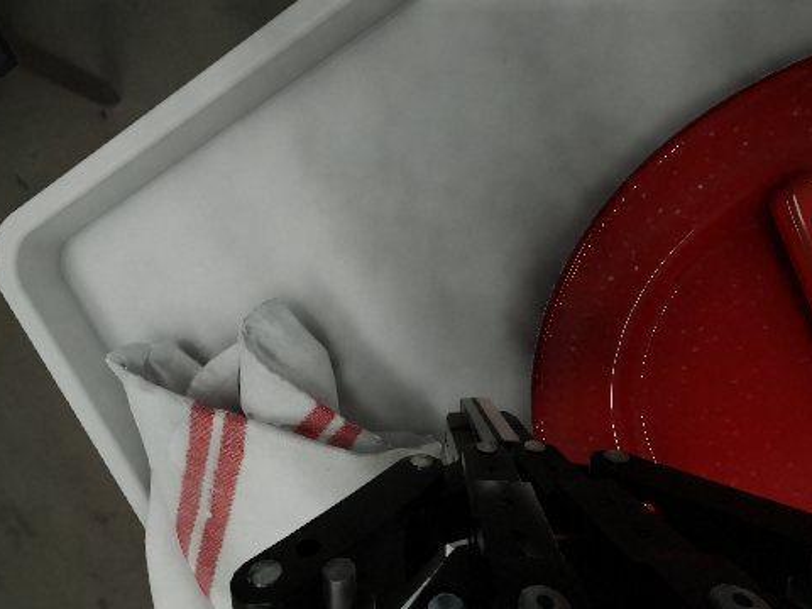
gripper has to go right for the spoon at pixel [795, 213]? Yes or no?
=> Yes.
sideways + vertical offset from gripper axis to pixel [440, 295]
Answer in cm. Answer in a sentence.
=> Aligning the claw with pixel [440, 295] in the gripper's frame takes 0.5 cm to the left and 4.0 cm up.
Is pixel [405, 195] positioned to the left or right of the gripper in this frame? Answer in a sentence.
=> To grasp pixel [405, 195], the jaws have to slide left.
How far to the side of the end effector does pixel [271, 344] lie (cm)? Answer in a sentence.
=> The off-center distance of pixel [271, 344] from the gripper centerline is 7.9 cm to the left.
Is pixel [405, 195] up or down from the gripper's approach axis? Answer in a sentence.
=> To aim directly at pixel [405, 195], the end effector must shift, in its own frame, up.
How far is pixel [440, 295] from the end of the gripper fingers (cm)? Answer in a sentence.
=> The distance from the fingertips to pixel [440, 295] is 6.5 cm.
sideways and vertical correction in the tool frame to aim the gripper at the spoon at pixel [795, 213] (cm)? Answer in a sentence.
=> The alignment correction needed for the spoon at pixel [795, 213] in the gripper's frame is 11.4 cm to the right and 7.6 cm up.
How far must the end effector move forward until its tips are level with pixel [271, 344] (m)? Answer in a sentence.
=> Looking down the gripper's axis, the fingertips are behind pixel [271, 344] by 0.028 m.
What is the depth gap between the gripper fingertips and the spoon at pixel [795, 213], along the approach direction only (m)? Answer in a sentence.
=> Along the gripper's pointing direction, the spoon at pixel [795, 213] lies ahead of the fingertips by 0.012 m.
